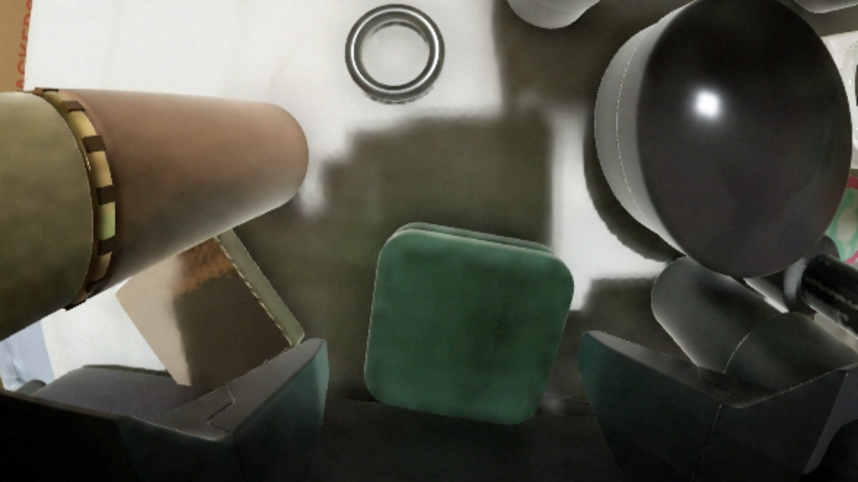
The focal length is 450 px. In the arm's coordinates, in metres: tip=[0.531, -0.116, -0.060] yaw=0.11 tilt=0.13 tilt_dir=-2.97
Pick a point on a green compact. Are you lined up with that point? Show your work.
Green compact: pixel (465, 325)
Going straight down, the gripper lands at: (457, 340)
Offset right in the image ≈ 0.001 m
Offset up in the image ≈ 0.004 m
Image right, in the arm's axes = (cos(yaw), sin(yaw)) = (cos(0.11), sin(0.11)) = (0.994, 0.110)
Image up, in the arm's axes = (-sin(yaw), cos(yaw)) = (-0.110, 0.994)
Move = offset right × image right + offset up × image up = 0.001 × (0.994, 0.110) + 0.004 × (-0.110, 0.994) = (0.001, 0.004) m
New position = tip + move = (0.531, -0.116) + (0.001, 0.004) = (0.532, -0.112) m
Length of the move = √(0.001² + 0.004²) = 0.004 m
Lined up (within 0.02 m)? 0.004 < 0.02, so yes
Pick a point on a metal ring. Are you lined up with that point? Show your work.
Metal ring: pixel (414, 19)
Going straight down, the gripper lands at: (457, 340)
Offset right in the image ≈ -0.013 m
Offset up in the image ≈ 0.085 m
Image right, in the arm's axes = (cos(yaw), sin(yaw)) = (cos(0.11), sin(0.11)) = (0.994, 0.110)
Image up, in the arm's axes = (-sin(yaw), cos(yaw)) = (-0.110, 0.994)
Move = offset right × image right + offset up × image up = -0.013 × (0.994, 0.110) + 0.085 × (-0.110, 0.994) = (-0.022, 0.083) m
New position = tip + move = (0.531, -0.116) + (-0.022, 0.083) = (0.509, -0.033) m
Length of the move = √((-0.022)² + 0.083²) = 0.086 m
Lined up (within 0.02 m)? 0.086 ≥ 0.02, so no
